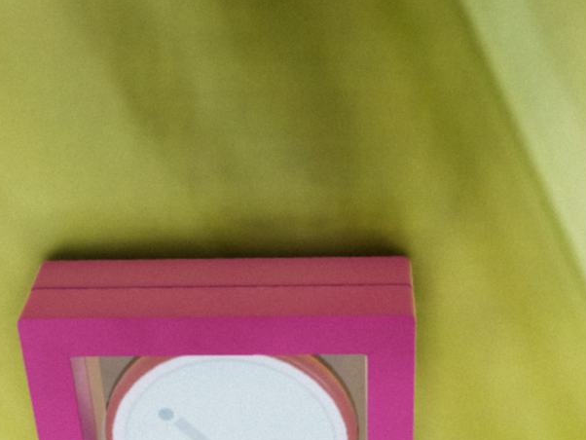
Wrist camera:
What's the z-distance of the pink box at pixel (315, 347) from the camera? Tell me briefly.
About 20.1 cm.
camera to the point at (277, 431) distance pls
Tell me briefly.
Roughly 21.9 cm.
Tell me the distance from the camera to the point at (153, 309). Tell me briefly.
Its depth is about 20.1 cm.
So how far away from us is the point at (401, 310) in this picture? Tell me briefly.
19.8 cm or so.
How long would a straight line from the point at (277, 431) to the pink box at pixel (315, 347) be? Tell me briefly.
Just about 2.7 cm.
